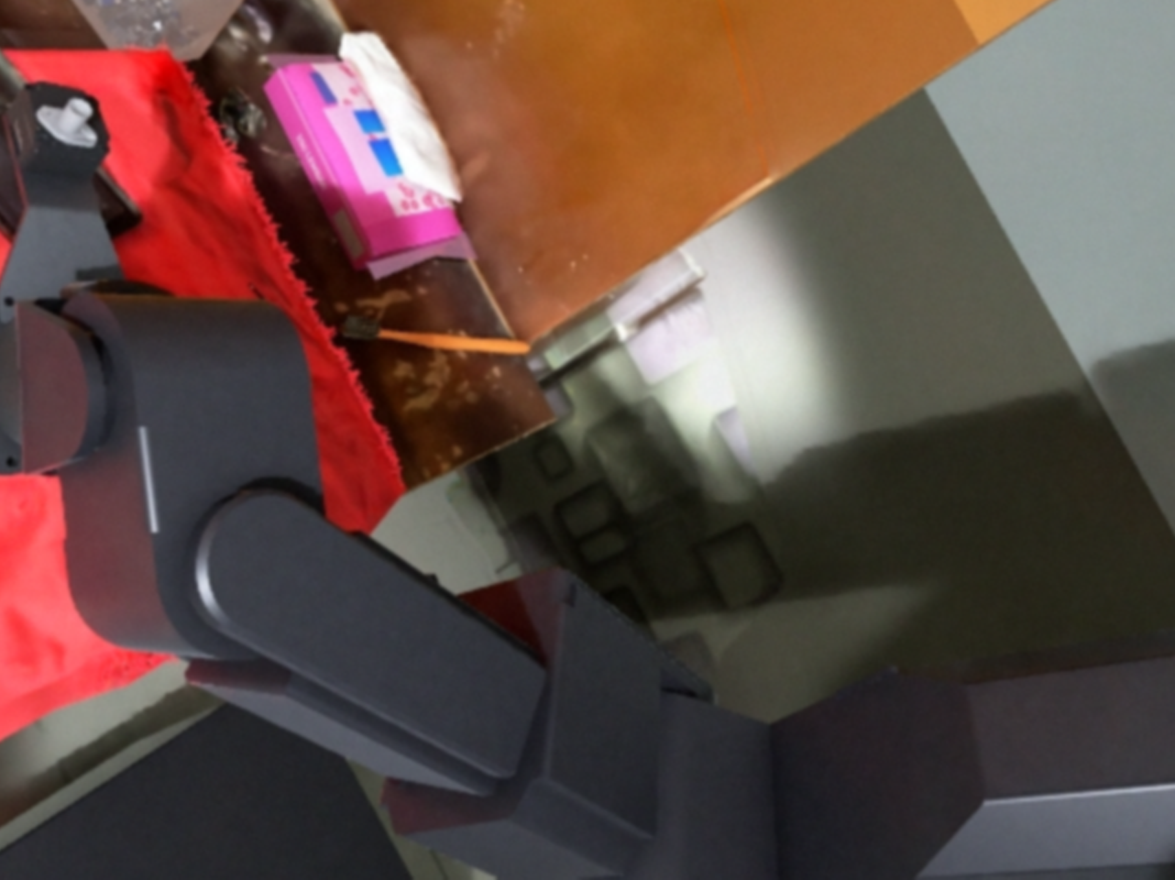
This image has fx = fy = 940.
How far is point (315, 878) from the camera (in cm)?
79.8
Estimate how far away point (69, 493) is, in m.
0.289
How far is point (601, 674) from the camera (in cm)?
39.0
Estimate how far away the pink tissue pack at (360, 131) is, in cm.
75.9
